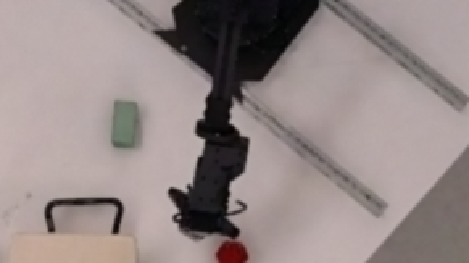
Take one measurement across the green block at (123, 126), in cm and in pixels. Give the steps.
True span: about 6.4 cm
Opposite edges: (122, 148), (126, 101)
Span in pixels = sqrt((126 - 122)^2 + (148 - 101)^2) = 47 px
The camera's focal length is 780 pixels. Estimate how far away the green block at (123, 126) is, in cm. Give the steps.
Depth = focal length * true span / span in pixels = 780 * 6.4 / 47 = 106.2 cm
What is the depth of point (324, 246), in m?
1.11
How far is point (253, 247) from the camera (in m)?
1.09
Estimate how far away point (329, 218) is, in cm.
111.6
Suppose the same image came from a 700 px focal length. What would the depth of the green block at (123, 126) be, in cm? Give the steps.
Depth = focal length * true span / span in pixels = 700 * 6.4 / 47 = 95.3 cm
